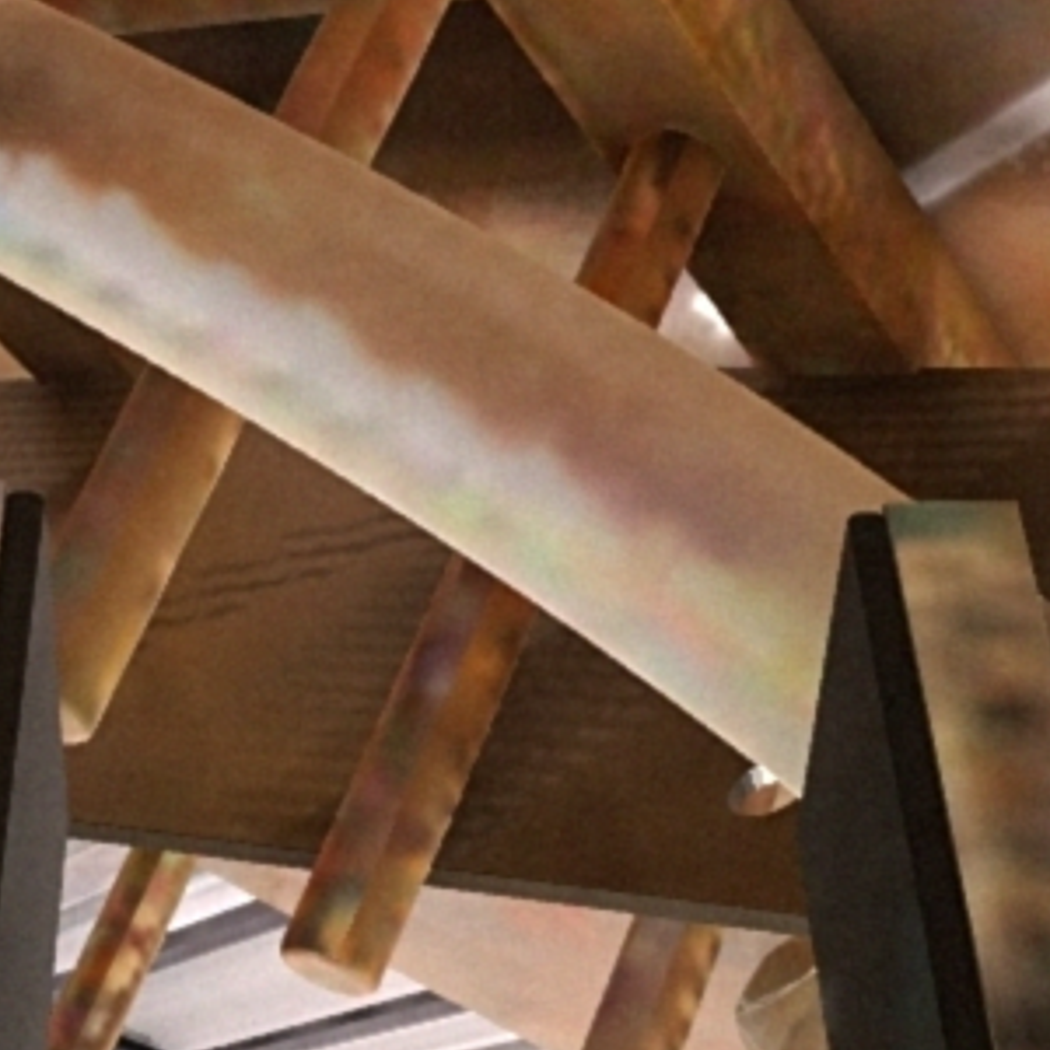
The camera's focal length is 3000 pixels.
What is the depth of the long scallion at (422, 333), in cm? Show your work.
Actual size ≈ 1.7 cm
Endpoints: (335, 468), (487, 234)
Size in pixels = √((487 − 335)² + (468 − 234)²) = 279 px
Depth = focal length × actual size / size in pixels = 3000 × 1.7 / 279 = 18.3 cm
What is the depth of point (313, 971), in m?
0.25
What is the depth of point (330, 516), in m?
0.33
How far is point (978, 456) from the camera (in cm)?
29.2
